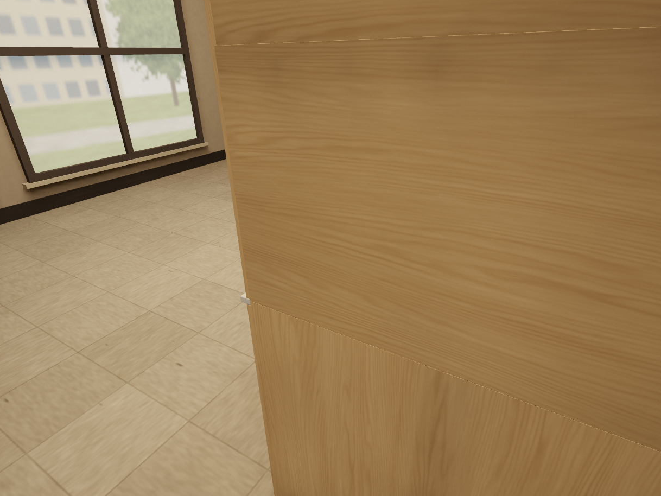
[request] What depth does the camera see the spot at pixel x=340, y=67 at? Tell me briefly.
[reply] About 33 centimetres.
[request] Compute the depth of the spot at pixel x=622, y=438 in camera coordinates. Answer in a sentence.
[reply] It's 32 centimetres away.
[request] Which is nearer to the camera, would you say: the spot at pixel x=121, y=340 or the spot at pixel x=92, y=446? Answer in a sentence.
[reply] That would be the spot at pixel x=92, y=446.
